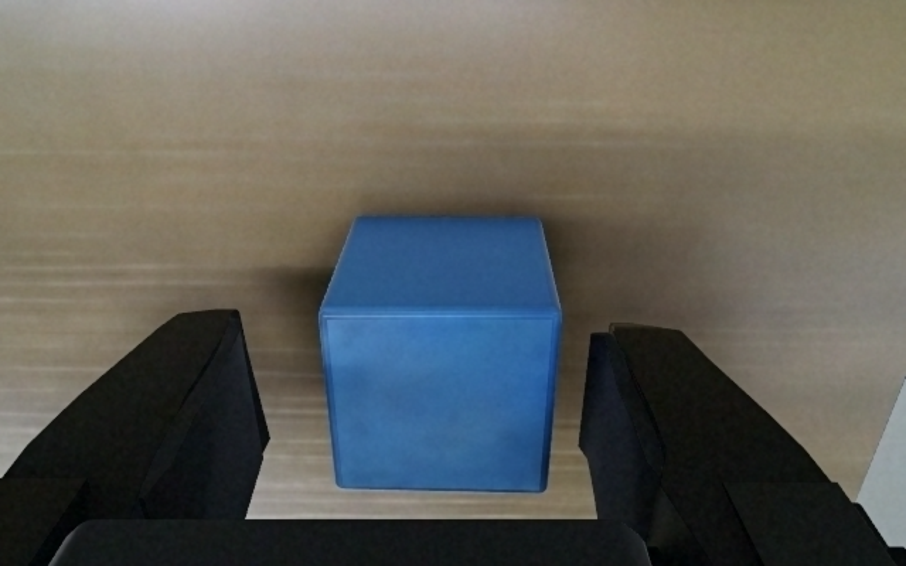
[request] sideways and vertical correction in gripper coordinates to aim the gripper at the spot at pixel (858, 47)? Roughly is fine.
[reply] Right by 0.06 metres, up by 0.05 metres
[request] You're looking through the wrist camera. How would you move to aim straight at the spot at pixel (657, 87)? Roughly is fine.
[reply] Right by 0.03 metres, up by 0.04 metres
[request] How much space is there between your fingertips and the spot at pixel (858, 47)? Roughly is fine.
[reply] 0.08 metres
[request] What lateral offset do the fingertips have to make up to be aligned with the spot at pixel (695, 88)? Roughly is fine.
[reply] Right by 0.04 metres
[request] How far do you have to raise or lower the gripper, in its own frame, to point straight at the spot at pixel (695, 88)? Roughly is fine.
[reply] Up by 0.04 metres
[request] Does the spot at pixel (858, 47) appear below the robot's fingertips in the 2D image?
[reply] No
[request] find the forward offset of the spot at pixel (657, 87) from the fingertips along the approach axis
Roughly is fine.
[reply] 0.01 metres
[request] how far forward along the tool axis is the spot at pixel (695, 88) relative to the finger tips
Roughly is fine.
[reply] 0.01 metres
